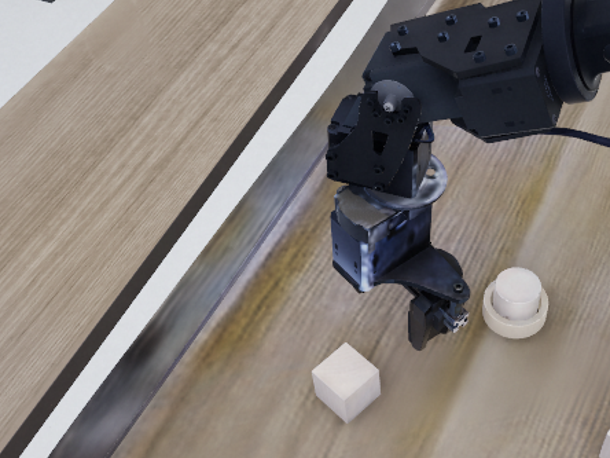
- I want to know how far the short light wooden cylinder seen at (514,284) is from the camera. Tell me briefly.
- Roughly 546 millimeters.
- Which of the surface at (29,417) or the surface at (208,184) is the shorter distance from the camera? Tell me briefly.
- The surface at (29,417), by the look of it.
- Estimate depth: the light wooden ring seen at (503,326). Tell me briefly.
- Depth: 549 millimeters.
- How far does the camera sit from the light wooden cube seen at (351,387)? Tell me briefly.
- 512 millimeters, roughly.
